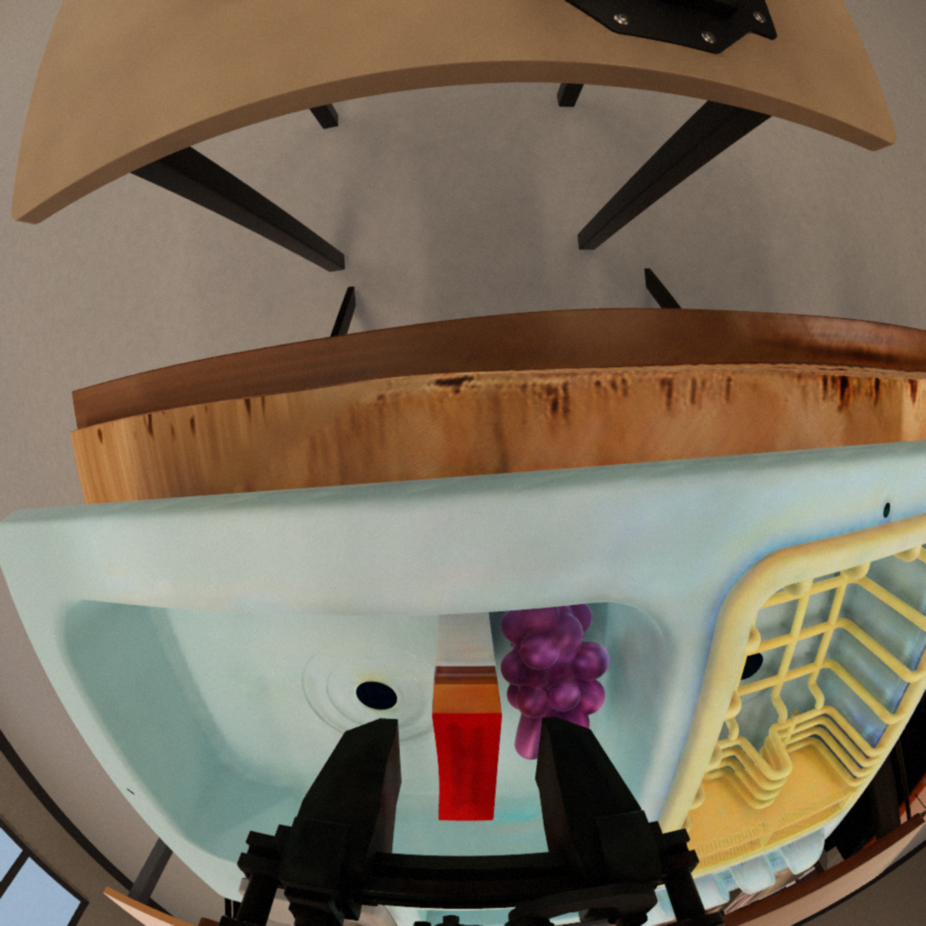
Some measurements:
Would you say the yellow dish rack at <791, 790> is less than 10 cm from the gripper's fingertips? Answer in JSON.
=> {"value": false}
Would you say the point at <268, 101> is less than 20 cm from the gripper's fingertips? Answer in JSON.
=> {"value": false}
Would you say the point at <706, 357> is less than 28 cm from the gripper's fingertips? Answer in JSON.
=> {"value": true}
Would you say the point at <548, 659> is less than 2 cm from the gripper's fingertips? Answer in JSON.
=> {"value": false}
